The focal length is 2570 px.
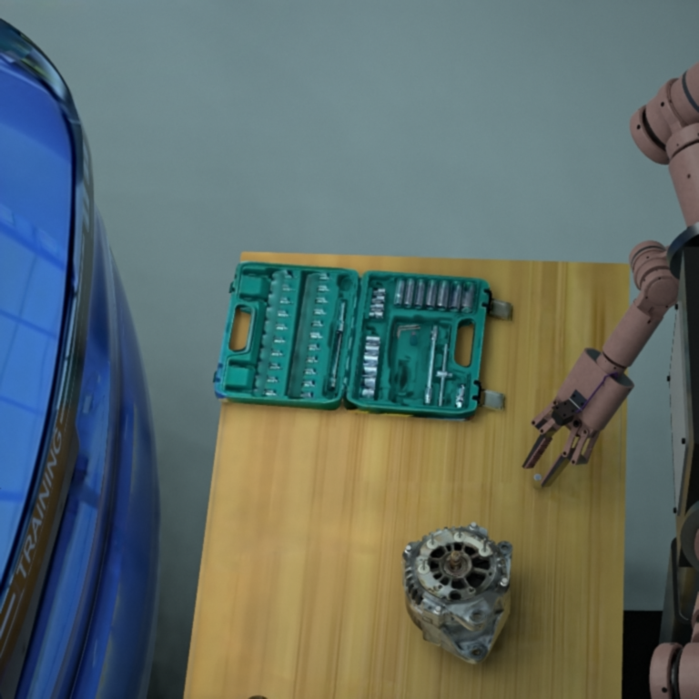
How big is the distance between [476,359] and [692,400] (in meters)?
0.84

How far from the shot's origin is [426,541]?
3.52 metres

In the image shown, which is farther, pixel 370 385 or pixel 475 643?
pixel 370 385

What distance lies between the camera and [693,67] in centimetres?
330.9

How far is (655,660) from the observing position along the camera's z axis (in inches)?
112.81

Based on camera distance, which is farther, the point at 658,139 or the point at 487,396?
the point at 487,396

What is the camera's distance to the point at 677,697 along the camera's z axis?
112.39 inches

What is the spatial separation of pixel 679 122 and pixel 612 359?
40.8 centimetres

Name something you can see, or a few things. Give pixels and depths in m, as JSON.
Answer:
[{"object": "silver alternator", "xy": [480, 596], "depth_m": 3.454}, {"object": "green socket set case", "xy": [299, 355], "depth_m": 3.862}]

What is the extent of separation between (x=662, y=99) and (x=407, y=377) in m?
0.69

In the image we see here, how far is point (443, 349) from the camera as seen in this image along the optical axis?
151.15 inches

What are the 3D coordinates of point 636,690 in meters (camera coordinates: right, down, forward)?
(0.454, 0.539, 4.056)

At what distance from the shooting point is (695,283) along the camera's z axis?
3114mm

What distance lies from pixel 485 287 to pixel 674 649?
112.2 centimetres

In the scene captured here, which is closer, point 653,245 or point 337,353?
point 653,245

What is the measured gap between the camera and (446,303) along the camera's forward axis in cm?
388.4

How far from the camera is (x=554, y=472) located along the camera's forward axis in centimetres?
366.0

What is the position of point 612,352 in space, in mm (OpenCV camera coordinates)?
(366, 4, 3576)
